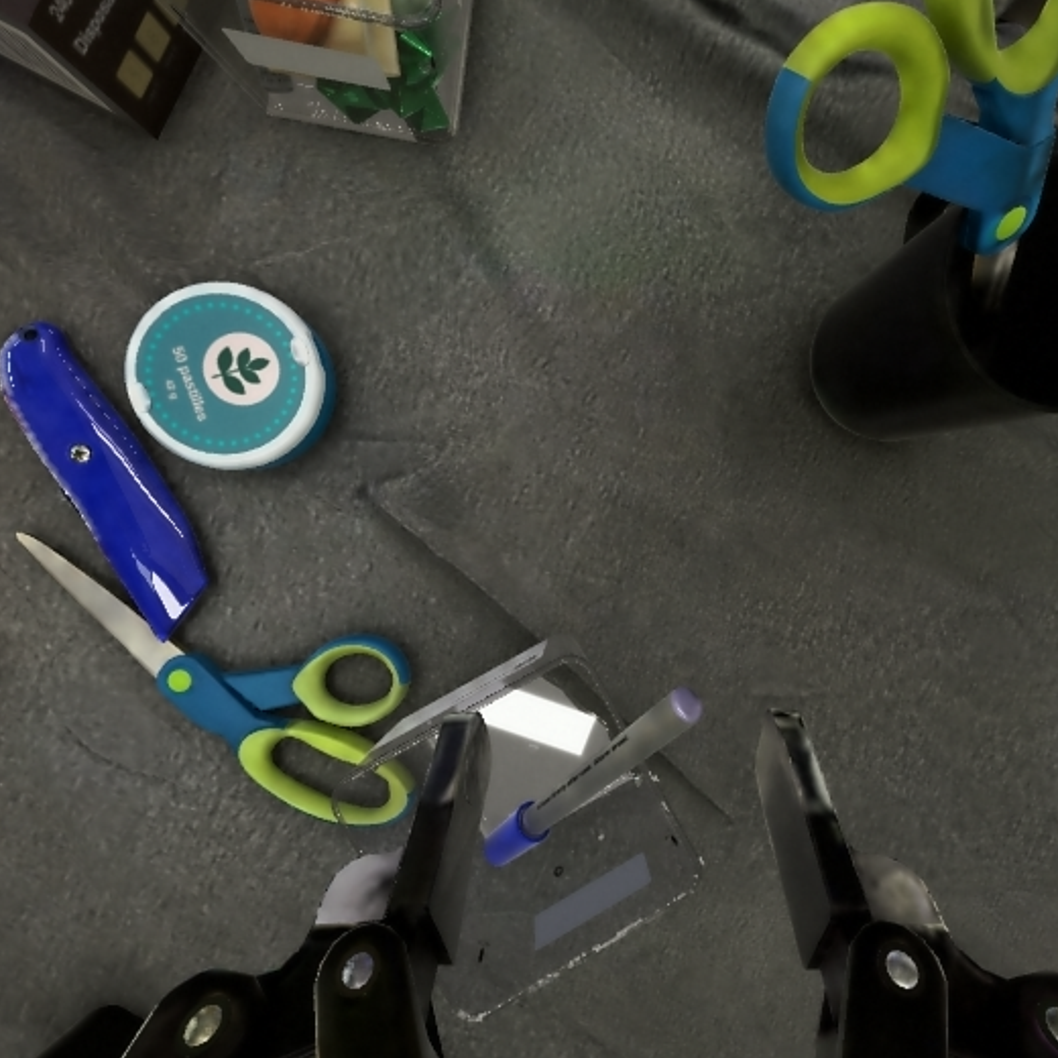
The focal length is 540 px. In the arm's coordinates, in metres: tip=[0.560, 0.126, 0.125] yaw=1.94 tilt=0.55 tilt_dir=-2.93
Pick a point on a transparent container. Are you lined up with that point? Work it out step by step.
Transparent container: at (249, 23)
Where the gripper would land: (586, 607)
Offset right in the image ≈ -0.118 m
Offset up in the image ≈ 0.213 m
Image right, in the arm's axes = (cos(yaw), sin(yaw)) = (cos(1.94), sin(1.94)) = (-0.361, 0.933)
Image up, in the arm's axes = (-sin(yaw), cos(yaw)) = (-0.933, -0.361)
Move = offset right × image right + offset up × image up = -0.118 × (-0.361, 0.933) + 0.213 × (-0.933, -0.361) = (-0.156, -0.187) m
Target = tip + move = (0.560, 0.126) + (-0.156, -0.187) = (0.404, -0.061) m
Distance to move = √((-0.156)² + (-0.187)²) = 0.244 m
Lined up (within 0.02 m)? 0.244 ≥ 0.02, so no
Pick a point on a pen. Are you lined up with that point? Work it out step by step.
Pen: at (625, 755)
Where the gripper would land: (586, 607)
Offset right in the image ≈ 0.007 m
Offset up in the image ≈ -0.032 m
Image right, in the arm's axes = (cos(yaw), sin(yaw)) = (cos(1.94), sin(1.94)) = (-0.361, 0.933)
Image up, in the arm's axes = (-sin(yaw), cos(yaw)) = (-0.933, -0.361)
Move = offset right × image right + offset up × image up = 0.007 × (-0.361, 0.933) + (-0.032) × (-0.933, -0.361) = (0.027, 0.018) m
Target = tip + move = (0.560, 0.126) + (0.027, 0.018) = (0.587, 0.144) m
Distance to move = √(0.027² + 0.018²) = 0.032 m
Lined up (within 0.02 m)? 0.032 ≥ 0.02, so no
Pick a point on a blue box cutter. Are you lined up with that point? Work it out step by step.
Blue box cutter: at (43, 405)
Where the gripper would land: (586, 607)
Offset right in the image ≈ -0.228 m
Offset up in the image ≈ 0.092 m
Image right, in the arm's axes = (cos(yaw), sin(yaw)) = (cos(1.94), sin(1.94)) = (-0.361, 0.933)
Image up, in the arm's axes = (-sin(yaw), cos(yaw)) = (-0.933, -0.361)
Move = offset right × image right + offset up × image up = -0.228 × (-0.361, 0.933) + 0.092 × (-0.933, -0.361) = (-0.004, -0.246) m
Target = tip + move = (0.560, 0.126) + (-0.004, -0.246) = (0.556, -0.120) m
Distance to move = √((-0.004)² + (-0.246)²) = 0.246 m
Lined up (within 0.02 m)? 0.246 ≥ 0.02, so no
